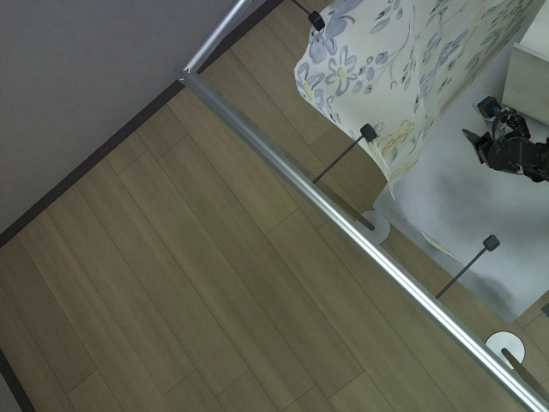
Q1. How far does the spot at pixel (166, 151) sit from the spot at pixel (215, 366)?
A: 0.6 m
B: 0.9 m
A1. B

Q2. Is the spot at pixel (455, 286) in excess of 1 m from the lens?
A: No
B: Yes
A2. B

Q3. What distance is the spot at pixel (46, 30) from the camera at?
A: 6.0 m
B: 3.5 m
C: 2.0 m
D: 1.2 m
A3. C

Q4. Is the spot at pixel (471, 163) farther from the camera than the spot at pixel (166, 151), or is it the other way around?
A: the spot at pixel (166, 151)
B: the spot at pixel (471, 163)
A4. A

Q5. Tell me the distance between the spot at pixel (455, 286) and the spot at pixel (97, 250).
A: 1.5 m
B: 0.8 m
C: 0.5 m
A5. A

Q6. How far from the spot at pixel (46, 30) is the spot at pixel (471, 163)?
A: 0.7 m
B: 1.4 m
C: 2.5 m
D: 4.5 m
A6. B

Q7. how far away is the spot at pixel (97, 250) from the camera in this shot
A: 2.0 m
B: 2.8 m
A7. B

Q8. What's the z-distance of the spot at pixel (540, 363) from the camera?
A: 0.8 m
B: 1.3 m
C: 3.9 m
D: 2.3 m
A8. D

